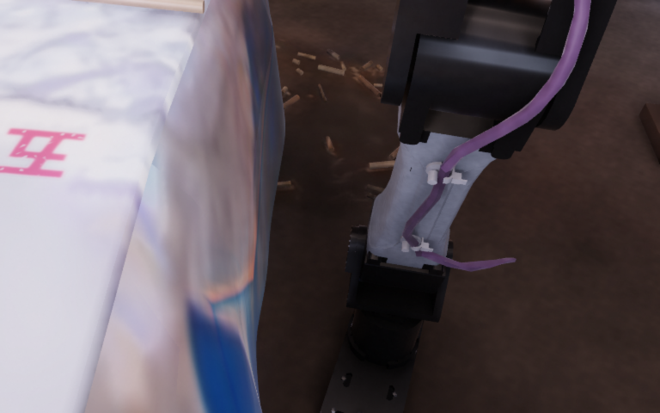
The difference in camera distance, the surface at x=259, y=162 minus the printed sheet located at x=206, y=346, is 19.7 centimeters.
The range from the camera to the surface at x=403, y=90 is 31.3 centimeters.
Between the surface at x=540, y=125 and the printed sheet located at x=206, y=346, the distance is 20.1 centimeters.
